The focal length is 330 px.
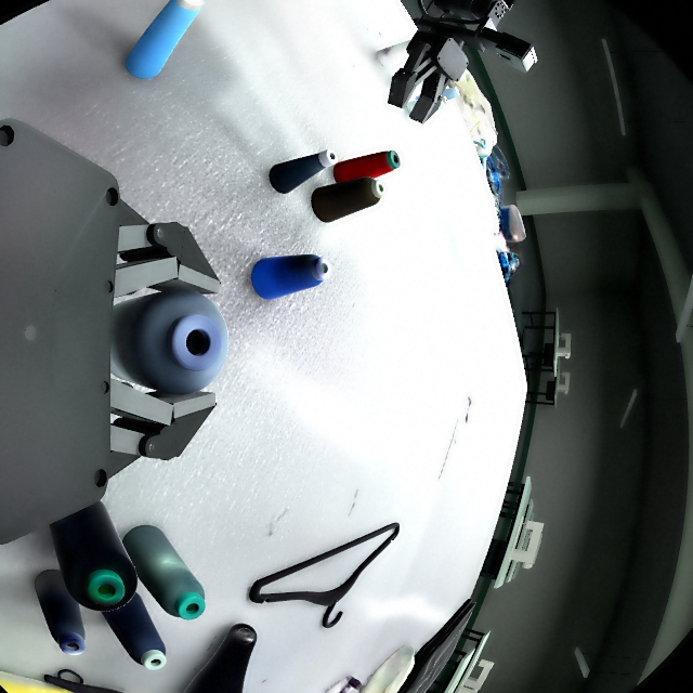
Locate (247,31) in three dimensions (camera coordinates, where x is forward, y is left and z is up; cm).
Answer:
(31.6, 14.4, 45.7)

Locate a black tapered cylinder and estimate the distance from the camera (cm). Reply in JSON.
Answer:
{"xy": [79, 534], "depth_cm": 15.8}

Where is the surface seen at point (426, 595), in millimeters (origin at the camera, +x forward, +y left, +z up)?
(871, -264, -823)

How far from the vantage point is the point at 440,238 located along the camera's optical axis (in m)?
0.794

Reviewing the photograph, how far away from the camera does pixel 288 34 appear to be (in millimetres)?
373

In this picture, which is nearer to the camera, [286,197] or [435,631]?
[286,197]

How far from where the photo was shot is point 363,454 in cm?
55.5

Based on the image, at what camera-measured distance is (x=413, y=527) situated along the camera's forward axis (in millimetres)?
735

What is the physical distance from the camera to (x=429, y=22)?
30.3cm

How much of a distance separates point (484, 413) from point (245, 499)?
1.021 metres

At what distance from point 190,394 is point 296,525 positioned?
14.85 inches

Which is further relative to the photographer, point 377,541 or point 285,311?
point 377,541

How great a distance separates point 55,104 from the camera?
16.6 centimetres

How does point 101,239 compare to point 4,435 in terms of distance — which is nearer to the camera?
point 4,435

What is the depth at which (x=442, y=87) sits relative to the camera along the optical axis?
1.241ft

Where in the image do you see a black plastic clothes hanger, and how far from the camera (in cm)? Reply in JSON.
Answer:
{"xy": [306, 596], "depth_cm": 43.5}

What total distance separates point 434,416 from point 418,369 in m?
0.157

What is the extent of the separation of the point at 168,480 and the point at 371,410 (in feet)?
1.187

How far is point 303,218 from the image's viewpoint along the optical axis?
43.3 centimetres
